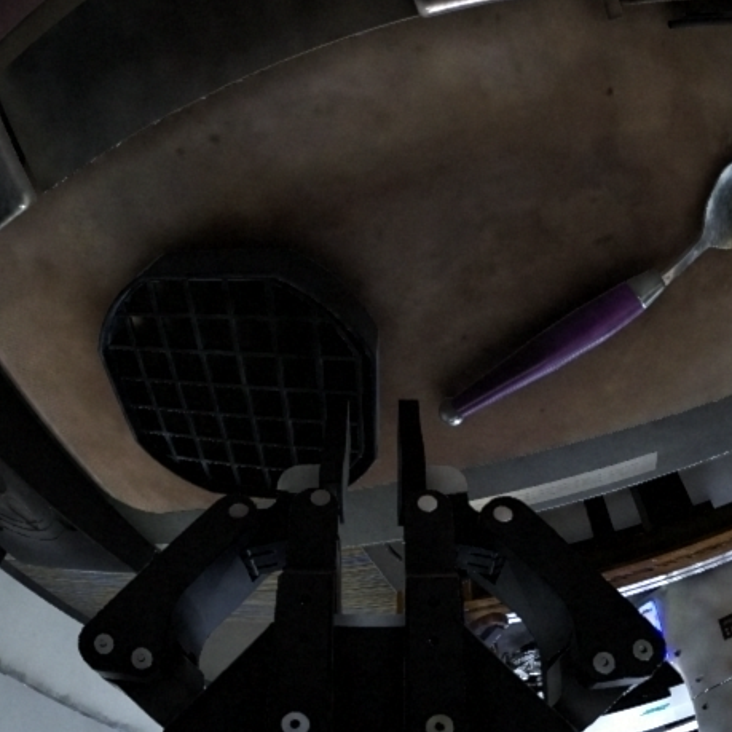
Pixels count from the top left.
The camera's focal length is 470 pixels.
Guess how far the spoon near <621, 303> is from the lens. Approx. 138 mm
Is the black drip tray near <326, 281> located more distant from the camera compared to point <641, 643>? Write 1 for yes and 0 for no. 1
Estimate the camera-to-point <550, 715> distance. Approx. 69 mm
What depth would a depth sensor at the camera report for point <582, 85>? Approx. 109 mm
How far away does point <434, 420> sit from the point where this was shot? Approx. 190 mm
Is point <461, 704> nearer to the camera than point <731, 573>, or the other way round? Point <461, 704>
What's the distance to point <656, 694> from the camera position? Approx. 616 mm
